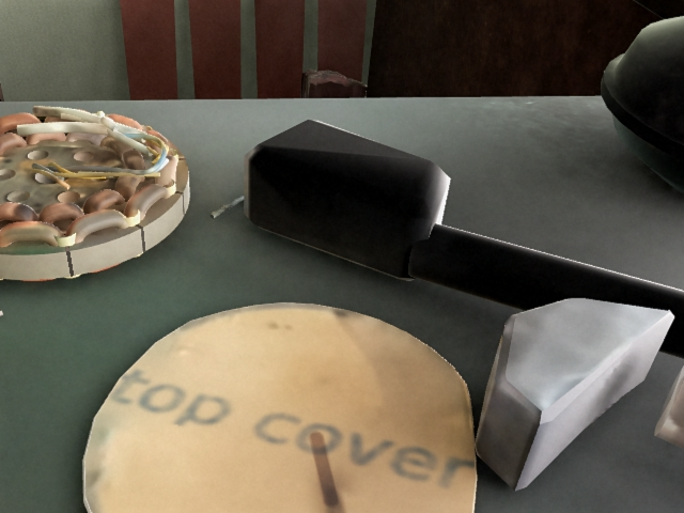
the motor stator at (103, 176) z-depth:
0.36 m
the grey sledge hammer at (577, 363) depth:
0.26 m
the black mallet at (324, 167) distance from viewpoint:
0.34 m
